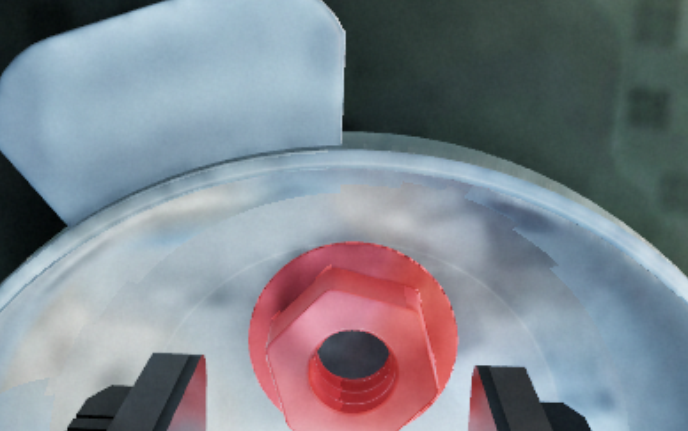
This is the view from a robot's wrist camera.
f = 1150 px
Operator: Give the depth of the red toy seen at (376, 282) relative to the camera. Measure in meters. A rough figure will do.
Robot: 0.17 m
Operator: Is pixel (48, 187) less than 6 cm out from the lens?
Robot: no
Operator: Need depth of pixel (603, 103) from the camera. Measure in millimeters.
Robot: 176 mm
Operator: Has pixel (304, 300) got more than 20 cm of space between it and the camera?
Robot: no
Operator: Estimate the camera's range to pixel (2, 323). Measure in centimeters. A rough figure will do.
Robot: 15 cm
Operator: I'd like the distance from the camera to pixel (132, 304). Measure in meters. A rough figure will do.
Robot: 0.17 m
